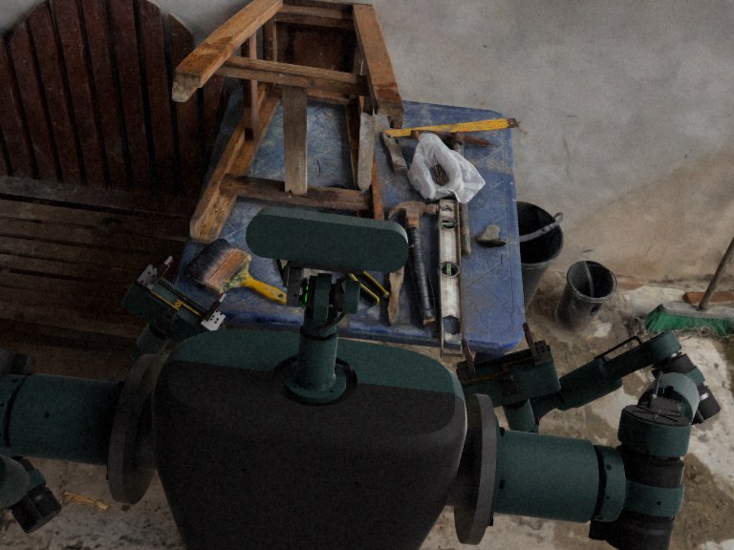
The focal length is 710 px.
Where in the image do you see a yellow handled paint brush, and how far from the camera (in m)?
(221,266), 1.537 m

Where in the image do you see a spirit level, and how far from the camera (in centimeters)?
(451,254), 162.2 centimeters

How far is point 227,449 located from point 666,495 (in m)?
0.475

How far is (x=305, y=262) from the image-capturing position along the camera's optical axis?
67.5cm

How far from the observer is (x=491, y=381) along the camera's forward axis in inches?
43.70

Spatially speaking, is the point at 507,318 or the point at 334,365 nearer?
the point at 334,365

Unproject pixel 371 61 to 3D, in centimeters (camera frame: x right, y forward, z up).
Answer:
(0.9, 145.4, 43.9)

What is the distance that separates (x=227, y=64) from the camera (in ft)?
4.647

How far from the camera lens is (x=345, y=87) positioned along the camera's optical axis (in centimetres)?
142.7

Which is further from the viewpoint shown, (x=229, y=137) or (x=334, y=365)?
(x=229, y=137)

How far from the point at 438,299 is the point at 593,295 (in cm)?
99.7

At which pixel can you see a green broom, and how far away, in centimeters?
(682, 317), 234.8 centimeters

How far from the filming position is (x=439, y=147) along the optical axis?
5.733 ft

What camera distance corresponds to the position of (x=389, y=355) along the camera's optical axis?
0.807 meters

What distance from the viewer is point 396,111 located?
1.314 meters

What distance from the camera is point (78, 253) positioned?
2.026 metres

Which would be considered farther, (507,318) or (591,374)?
(507,318)

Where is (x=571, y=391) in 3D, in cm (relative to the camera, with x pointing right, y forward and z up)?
(34.1, 118.2, -19.6)

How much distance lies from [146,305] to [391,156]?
0.869 metres

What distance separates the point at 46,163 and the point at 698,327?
84.22 inches
